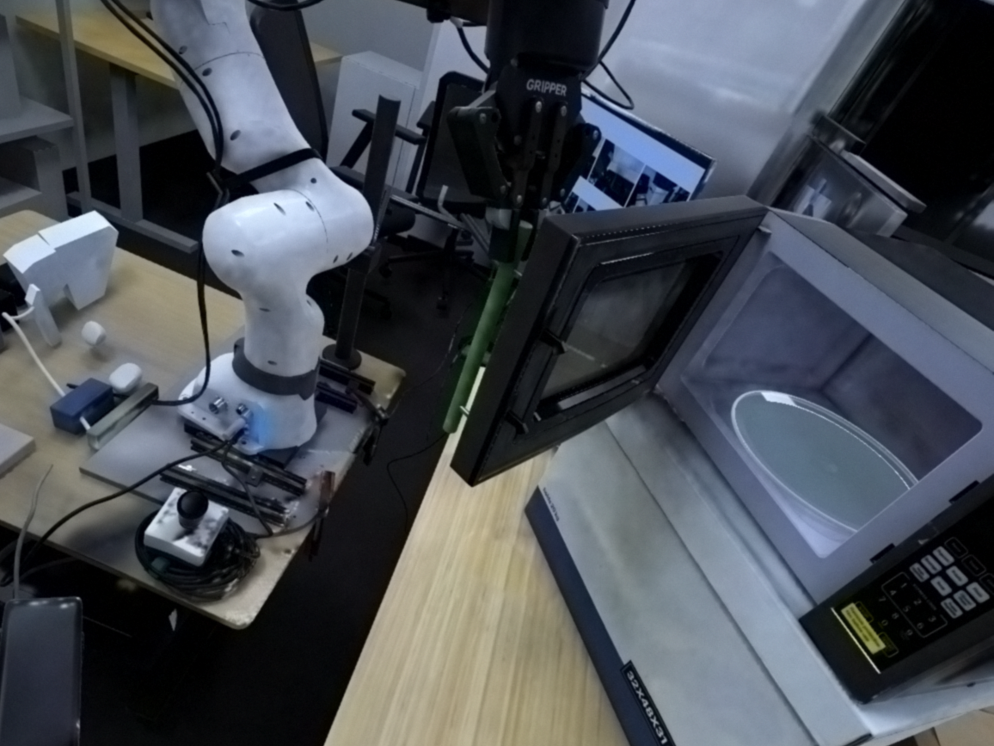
1. For a two-finger grasp, how wide is the white box seen at (x=183, y=515) in cm?
The white box seen at (x=183, y=515): about 10 cm.
2. Okay, the dark blue box seen at (x=95, y=391) versus the white box seen at (x=183, y=515): which one's closer to the camera?
The white box is nearer the lens.
3. Where along the depth axis is the glass turntable plate seen at (x=800, y=455), counting from the camera in cm?
The depth is 67 cm.
